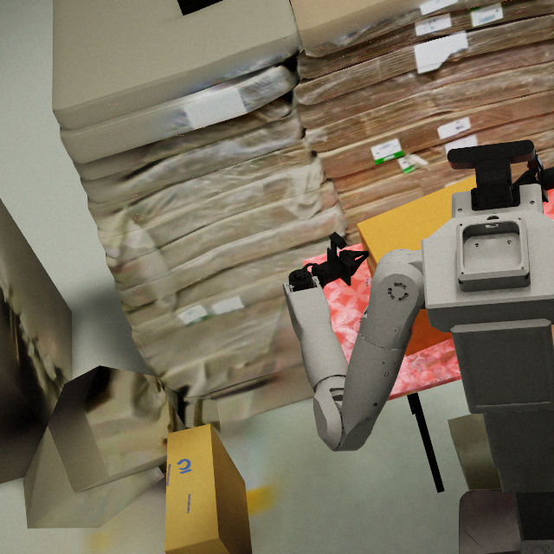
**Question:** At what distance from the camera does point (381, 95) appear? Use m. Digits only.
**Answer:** 3.03

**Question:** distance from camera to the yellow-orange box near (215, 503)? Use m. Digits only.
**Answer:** 3.21

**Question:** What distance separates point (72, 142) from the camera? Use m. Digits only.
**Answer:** 2.93

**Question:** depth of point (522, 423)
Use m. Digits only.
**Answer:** 2.43

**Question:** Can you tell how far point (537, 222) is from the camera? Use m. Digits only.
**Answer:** 1.95

